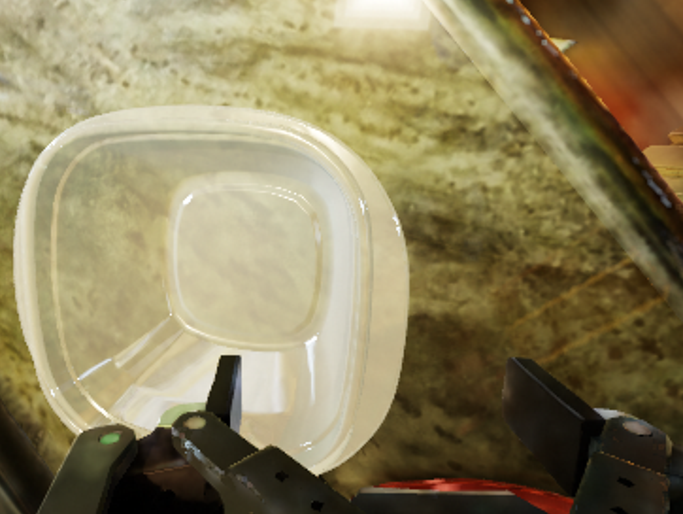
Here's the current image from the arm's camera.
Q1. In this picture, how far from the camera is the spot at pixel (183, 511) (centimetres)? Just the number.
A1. 10.0

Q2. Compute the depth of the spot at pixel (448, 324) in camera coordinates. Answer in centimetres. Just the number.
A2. 26.0

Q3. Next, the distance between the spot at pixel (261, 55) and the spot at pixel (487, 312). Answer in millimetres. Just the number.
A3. 178

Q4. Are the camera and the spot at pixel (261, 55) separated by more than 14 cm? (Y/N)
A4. Y

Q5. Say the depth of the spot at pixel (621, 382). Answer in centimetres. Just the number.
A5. 25.8

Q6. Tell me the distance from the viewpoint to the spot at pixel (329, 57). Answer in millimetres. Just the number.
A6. 236

